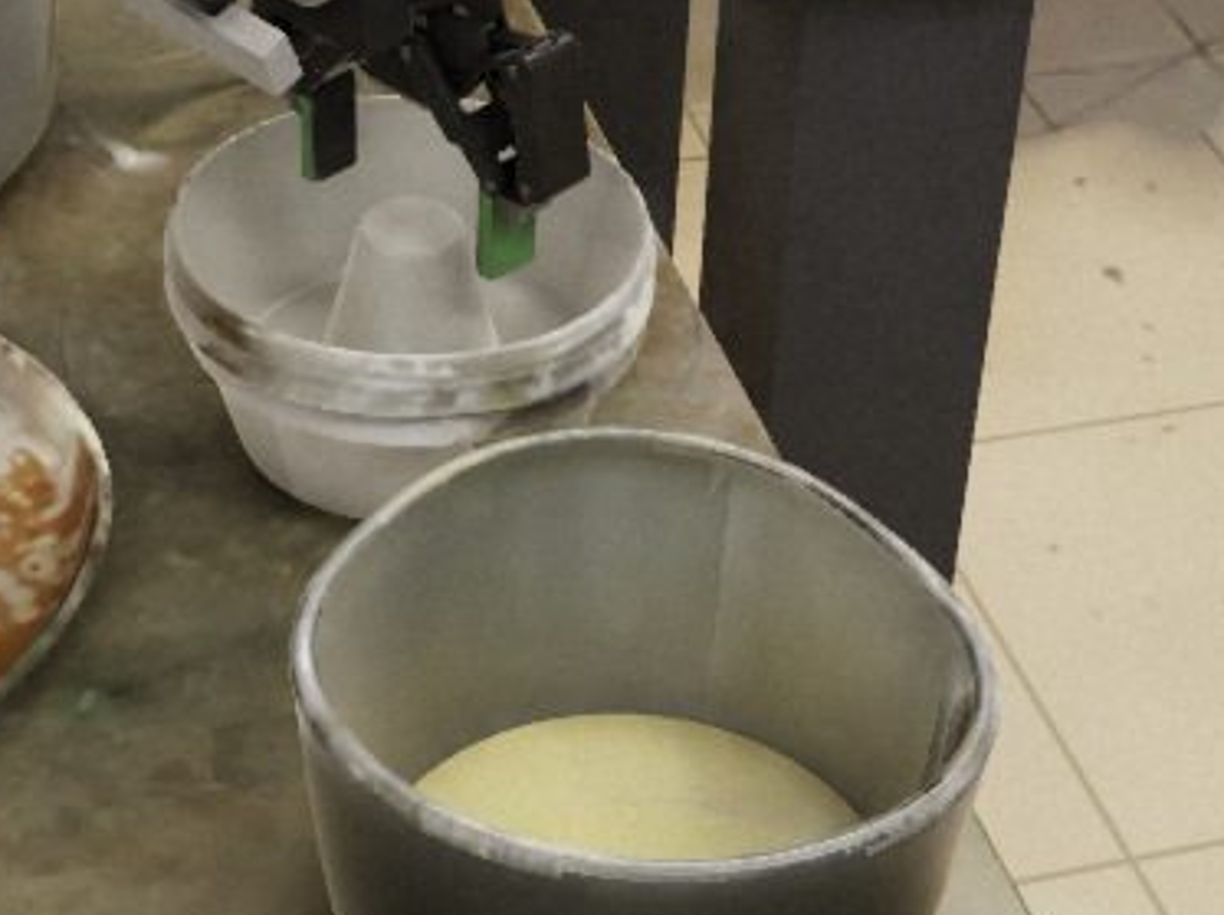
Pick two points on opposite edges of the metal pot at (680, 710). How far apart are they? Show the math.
Physical size ≈ 21.5 cm
Edges: (295, 708), (1000, 708)
Apparent size = 1000 − 295 = 705 px
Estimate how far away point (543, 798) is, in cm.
105.2
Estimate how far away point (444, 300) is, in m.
1.176
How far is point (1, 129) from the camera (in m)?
1.322
